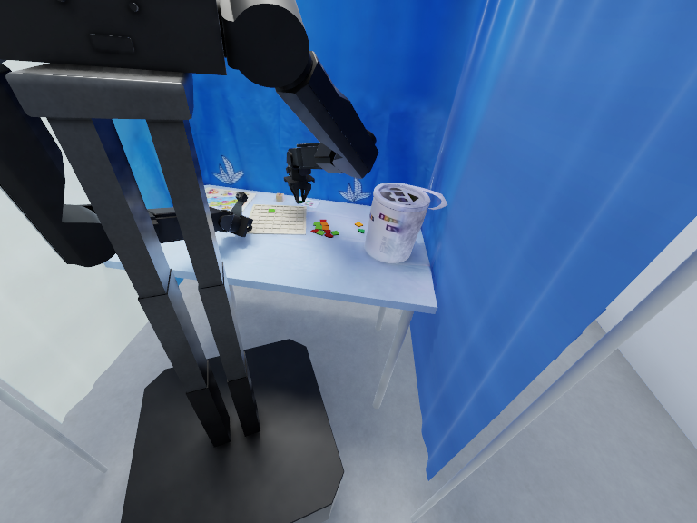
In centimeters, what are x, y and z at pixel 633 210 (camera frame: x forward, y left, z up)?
(28.5, -29.4, 5.3)

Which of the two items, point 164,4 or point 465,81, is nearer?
point 164,4

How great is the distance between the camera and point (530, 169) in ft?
1.550

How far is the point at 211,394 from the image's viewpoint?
0.718 meters

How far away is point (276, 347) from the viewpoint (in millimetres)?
1203

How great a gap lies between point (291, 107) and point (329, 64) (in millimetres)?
555

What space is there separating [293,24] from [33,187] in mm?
484

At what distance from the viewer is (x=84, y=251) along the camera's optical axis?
548 millimetres

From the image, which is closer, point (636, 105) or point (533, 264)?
point (636, 105)

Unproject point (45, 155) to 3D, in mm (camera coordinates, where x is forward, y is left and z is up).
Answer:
(439, 478, 167)

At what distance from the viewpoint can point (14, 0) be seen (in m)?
0.306

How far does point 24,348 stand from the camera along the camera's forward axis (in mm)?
651

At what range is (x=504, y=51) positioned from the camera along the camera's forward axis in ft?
2.031

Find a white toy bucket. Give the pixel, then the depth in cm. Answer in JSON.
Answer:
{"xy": [388, 246], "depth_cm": 90.0}

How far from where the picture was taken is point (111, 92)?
0.307 metres

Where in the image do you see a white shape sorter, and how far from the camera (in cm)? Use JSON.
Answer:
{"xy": [425, 201], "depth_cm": 85.8}

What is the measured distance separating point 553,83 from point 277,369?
45.96 inches

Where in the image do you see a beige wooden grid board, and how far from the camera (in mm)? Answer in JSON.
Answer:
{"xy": [289, 215], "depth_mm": 1117}

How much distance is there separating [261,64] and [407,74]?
0.709 meters

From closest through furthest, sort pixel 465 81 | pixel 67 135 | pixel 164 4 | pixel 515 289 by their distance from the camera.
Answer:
pixel 67 135 < pixel 164 4 < pixel 515 289 < pixel 465 81
